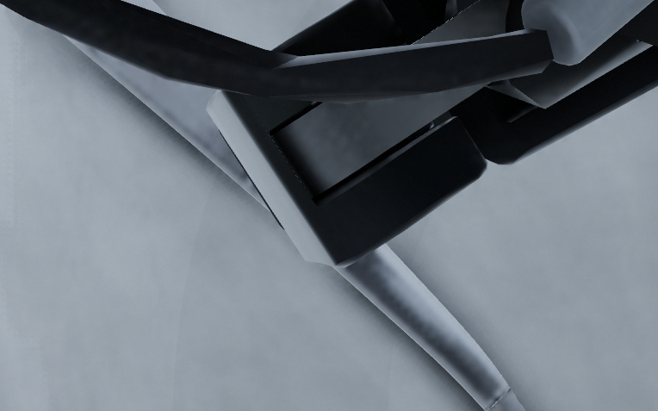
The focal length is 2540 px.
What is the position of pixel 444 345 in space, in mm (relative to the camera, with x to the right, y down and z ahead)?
(20, 24, 430)

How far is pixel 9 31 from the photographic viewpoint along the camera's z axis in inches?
17.26

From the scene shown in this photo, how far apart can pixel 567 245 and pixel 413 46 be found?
9.25 inches

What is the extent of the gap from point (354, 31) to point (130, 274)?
0.448 ft

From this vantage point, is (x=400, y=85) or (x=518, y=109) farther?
(x=518, y=109)

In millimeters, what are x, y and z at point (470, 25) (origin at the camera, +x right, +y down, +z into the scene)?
(17, -22, 306)

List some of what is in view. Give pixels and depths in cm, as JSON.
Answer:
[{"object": "fork", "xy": [429, 320], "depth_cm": 43.1}]

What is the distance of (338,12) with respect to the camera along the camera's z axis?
0.307 meters

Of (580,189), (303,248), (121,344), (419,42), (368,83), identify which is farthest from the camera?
(580,189)

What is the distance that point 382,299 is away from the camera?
1.412 ft

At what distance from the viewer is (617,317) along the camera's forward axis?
457 mm

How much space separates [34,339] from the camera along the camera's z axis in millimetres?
420

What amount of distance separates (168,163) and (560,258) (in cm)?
7.3

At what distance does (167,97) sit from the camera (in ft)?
1.428

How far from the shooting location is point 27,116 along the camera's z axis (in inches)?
17.11

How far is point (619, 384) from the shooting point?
1.488ft

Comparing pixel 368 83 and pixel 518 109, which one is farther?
pixel 518 109

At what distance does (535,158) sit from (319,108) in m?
0.164
